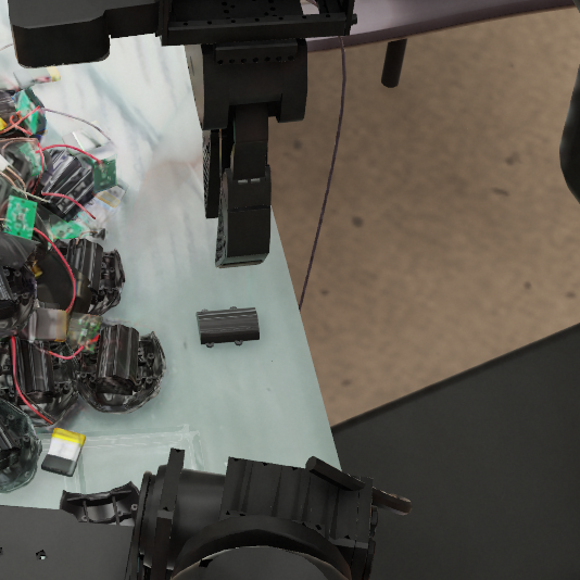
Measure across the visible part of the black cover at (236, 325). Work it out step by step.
True size: about 3.8 cm
Edges: (198, 329), (258, 324)
Size in pixels = sqrt((258 - 198)^2 + (329 - 324)^2) = 60 px
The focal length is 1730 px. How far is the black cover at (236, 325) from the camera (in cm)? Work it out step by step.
Depth = focal length * true size / size in pixels = 1730 * 3.8 / 60 = 109.6 cm
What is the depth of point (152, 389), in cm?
105.0
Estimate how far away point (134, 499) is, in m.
1.008
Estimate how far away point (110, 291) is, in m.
1.088
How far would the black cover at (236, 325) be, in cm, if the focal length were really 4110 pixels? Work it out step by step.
Depth = focal length * true size / size in pixels = 4110 * 3.8 / 60 = 260.3 cm
